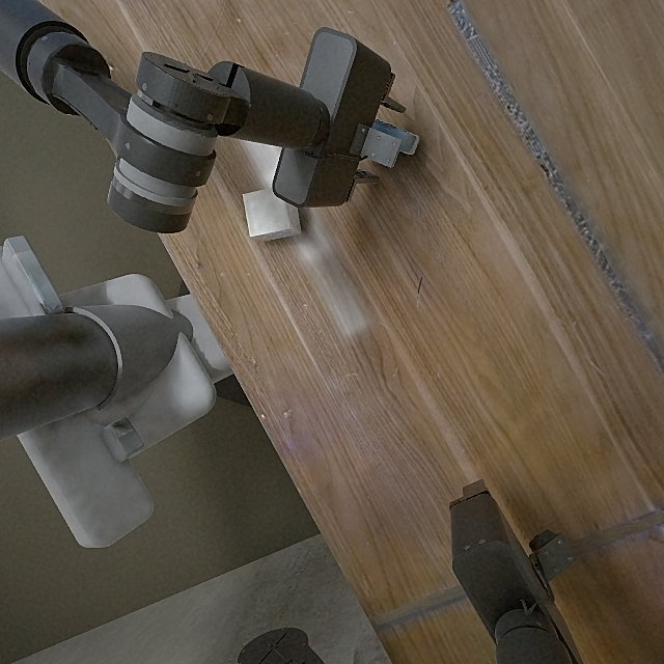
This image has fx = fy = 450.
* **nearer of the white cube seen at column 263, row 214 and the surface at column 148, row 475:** The white cube seen at column 263, row 214.
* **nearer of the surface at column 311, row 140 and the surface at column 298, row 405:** The surface at column 311, row 140.
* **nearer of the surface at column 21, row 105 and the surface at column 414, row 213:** The surface at column 414, row 213.
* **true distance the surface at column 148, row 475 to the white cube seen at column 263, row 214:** 144.6 cm.
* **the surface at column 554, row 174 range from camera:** 52.5 cm.
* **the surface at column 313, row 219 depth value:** 58.5 cm.
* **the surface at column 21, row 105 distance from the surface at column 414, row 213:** 175.0 cm.
